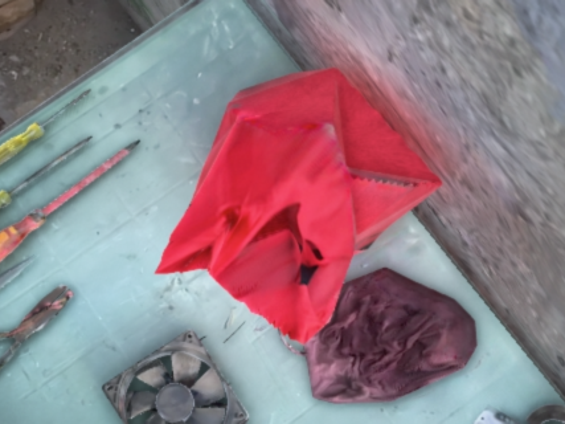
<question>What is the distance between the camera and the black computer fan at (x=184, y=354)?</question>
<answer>1.57 metres</answer>
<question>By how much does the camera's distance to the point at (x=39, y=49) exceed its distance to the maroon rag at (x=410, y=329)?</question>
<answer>0.87 metres</answer>
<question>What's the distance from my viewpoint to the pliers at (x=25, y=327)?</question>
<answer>1.59 metres</answer>
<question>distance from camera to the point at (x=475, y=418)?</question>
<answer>1.58 metres</answer>
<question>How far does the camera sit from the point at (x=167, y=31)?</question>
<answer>1.69 metres</answer>
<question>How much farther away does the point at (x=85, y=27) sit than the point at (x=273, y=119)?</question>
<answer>1.00 metres</answer>
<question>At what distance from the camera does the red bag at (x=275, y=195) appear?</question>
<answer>1.40 metres</answer>
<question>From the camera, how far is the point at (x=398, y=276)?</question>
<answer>1.61 metres</answer>
